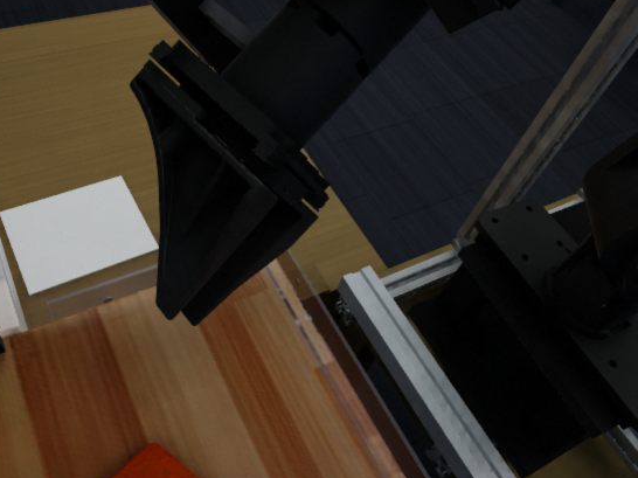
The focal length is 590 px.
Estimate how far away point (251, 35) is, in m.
0.312
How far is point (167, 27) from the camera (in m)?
0.893
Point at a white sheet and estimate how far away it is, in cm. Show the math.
Pixel: (61, 254)
Edge pixels: (14, 254), (138, 209)
Size in pixels = sqrt((138 - 14)**2 + (254 - 209)**2) = 132 px
True size ~ 14.0 cm
Depth = focal length * true size / size in pixels = 590 * 14.0 / 132 = 62.6 cm
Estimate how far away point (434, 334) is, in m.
0.553
